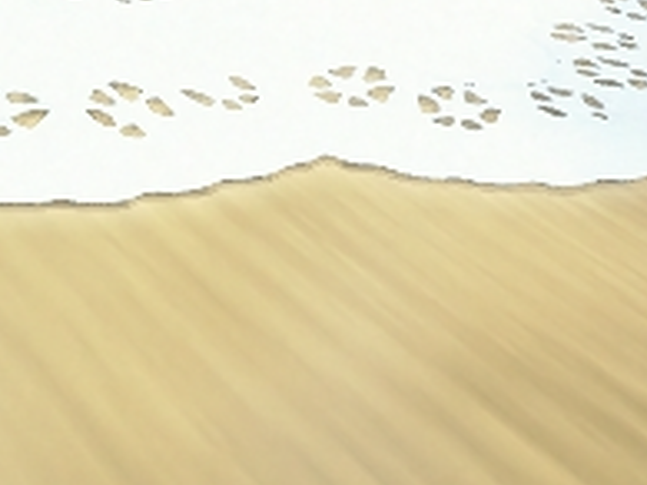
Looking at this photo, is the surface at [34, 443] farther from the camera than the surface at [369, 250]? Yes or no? no
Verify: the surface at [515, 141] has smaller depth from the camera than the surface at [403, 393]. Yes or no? no
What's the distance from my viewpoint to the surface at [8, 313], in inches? around 5.1 in
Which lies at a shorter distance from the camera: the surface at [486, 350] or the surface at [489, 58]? the surface at [486, 350]
